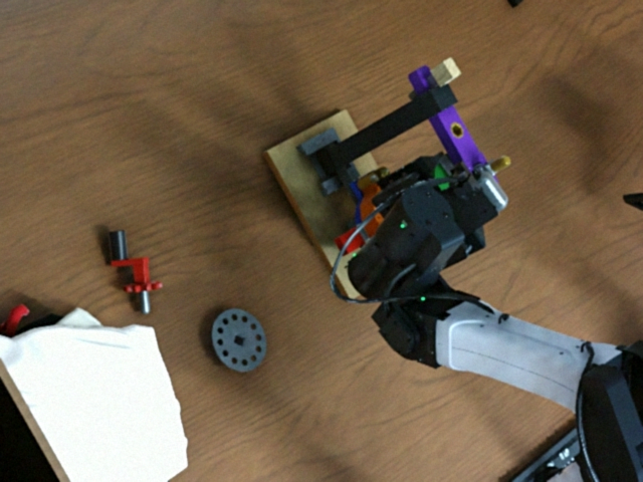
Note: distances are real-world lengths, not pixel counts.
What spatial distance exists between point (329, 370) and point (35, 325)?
381 mm

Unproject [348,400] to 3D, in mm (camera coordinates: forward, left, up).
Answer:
(1766, -30, -179)

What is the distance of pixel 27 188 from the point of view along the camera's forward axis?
160.6cm

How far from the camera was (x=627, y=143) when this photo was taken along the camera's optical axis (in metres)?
2.190

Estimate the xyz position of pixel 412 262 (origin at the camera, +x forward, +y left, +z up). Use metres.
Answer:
(1.536, -0.089, -0.021)

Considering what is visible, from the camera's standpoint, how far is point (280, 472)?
5.524 feet

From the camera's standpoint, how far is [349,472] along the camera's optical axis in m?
1.737

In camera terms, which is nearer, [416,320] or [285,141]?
[416,320]

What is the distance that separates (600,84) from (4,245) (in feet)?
3.171

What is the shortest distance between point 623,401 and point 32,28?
2.409 ft

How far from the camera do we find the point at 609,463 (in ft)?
4.606

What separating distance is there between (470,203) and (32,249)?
446mm

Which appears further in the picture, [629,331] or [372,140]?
[629,331]

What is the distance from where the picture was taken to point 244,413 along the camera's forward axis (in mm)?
1679

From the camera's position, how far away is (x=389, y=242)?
1.533m

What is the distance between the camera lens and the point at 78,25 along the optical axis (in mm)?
1704

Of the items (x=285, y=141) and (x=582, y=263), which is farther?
(x=582, y=263)

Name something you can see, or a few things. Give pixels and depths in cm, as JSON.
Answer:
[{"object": "wooden block peg", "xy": [450, 71], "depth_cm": 164.7}, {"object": "disc", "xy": [235, 349], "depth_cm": 167.4}, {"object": "crank", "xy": [142, 270], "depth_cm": 162.0}, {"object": "black post", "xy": [409, 115], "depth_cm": 169.8}]
